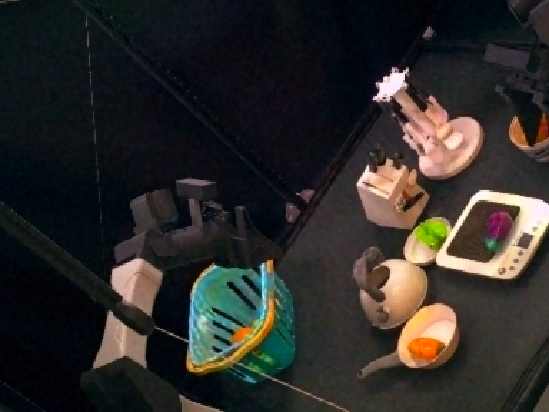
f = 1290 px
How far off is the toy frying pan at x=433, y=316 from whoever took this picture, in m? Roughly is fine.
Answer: Depth: 2.1m.
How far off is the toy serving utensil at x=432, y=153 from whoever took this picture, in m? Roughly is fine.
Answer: Depth: 2.3m.
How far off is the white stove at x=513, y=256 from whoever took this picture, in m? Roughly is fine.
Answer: Depth: 2.1m.
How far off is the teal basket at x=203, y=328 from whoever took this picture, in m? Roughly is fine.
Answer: Depth: 2.4m.
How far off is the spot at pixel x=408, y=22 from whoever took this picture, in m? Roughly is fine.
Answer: Depth: 2.6m.
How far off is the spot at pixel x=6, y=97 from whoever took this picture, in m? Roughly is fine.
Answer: Depth: 2.2m.
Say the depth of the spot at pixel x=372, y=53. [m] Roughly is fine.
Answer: Roughly 2.6m.
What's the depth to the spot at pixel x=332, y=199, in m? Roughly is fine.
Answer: About 2.5m from the camera.
